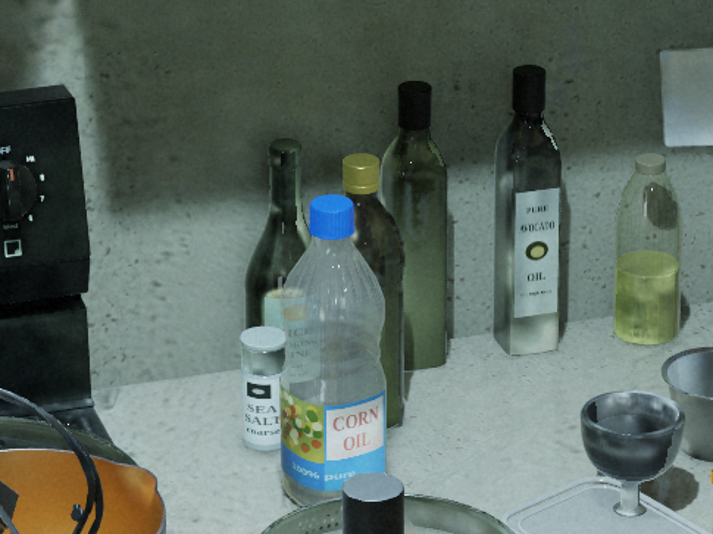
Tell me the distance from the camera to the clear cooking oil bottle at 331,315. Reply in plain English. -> Close to 11.4 feet.
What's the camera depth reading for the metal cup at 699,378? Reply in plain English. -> Depth: 12.1 feet.
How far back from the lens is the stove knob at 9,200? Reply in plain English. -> It's 11.5 feet away.
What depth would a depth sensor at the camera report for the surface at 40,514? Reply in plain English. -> Roughly 10.8 feet.
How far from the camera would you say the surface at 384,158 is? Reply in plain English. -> Roughly 12.3 feet.
